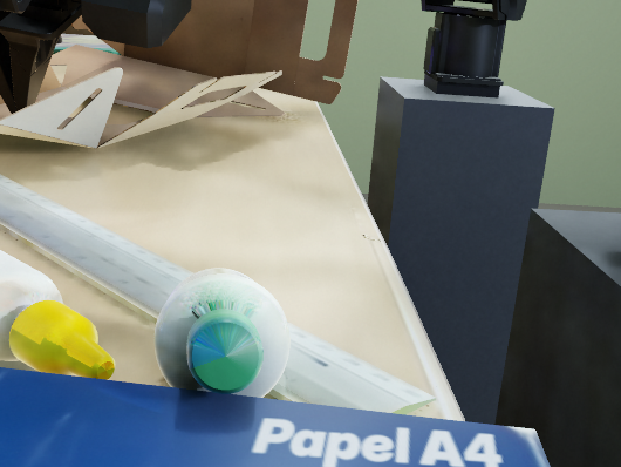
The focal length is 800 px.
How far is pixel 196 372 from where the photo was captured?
0.141 meters

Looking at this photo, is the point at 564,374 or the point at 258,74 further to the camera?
the point at 258,74

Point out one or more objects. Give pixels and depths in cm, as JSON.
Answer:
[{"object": "ruler", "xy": [79, 250], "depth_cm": 27.7}]

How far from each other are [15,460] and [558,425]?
10.76 inches

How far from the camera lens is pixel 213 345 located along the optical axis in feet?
0.463

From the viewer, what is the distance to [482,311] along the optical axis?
2.586 feet

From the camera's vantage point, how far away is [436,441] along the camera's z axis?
0.142 metres

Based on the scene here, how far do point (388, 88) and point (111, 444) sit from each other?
694 mm

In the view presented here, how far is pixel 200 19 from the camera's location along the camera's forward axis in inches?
23.56

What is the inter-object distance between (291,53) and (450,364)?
375mm

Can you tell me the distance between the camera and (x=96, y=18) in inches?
15.74

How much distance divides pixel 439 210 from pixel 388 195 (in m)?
0.052

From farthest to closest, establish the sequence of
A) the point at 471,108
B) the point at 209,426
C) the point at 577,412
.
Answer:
1. the point at 471,108
2. the point at 577,412
3. the point at 209,426

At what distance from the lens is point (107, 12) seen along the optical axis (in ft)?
1.302

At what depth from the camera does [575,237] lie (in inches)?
13.88

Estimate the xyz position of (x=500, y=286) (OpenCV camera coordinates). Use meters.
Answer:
(0.186, 0.052, 0.781)

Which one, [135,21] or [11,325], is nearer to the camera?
[11,325]

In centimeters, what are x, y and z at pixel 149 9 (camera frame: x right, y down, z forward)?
(-7.9, -10.9, 39.4)
